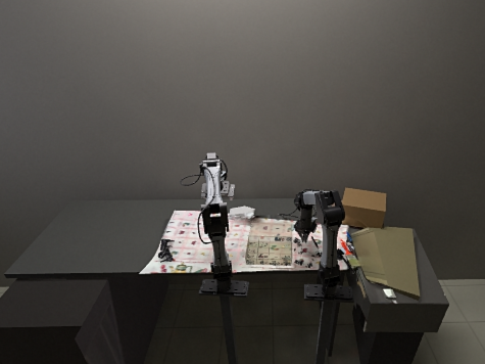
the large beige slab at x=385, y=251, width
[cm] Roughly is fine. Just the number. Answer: 43
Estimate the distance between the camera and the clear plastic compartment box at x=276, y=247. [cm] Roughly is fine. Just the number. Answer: 163
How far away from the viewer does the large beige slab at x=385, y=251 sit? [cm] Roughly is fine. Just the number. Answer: 165
